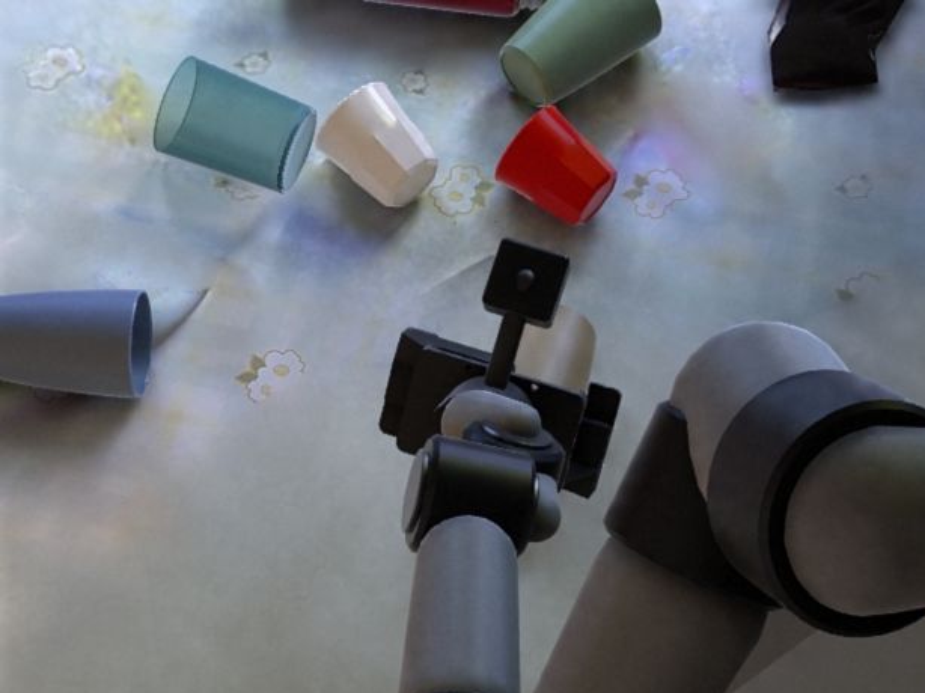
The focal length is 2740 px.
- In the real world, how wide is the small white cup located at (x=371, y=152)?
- 0.06 metres
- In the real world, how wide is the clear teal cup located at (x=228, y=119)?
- 0.07 metres
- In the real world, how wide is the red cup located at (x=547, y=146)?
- 0.06 metres
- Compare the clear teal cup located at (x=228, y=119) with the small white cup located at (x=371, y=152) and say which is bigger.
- the clear teal cup
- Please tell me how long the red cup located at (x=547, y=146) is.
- 0.08 metres
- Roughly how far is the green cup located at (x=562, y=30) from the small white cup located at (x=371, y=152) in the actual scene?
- 0.17 metres
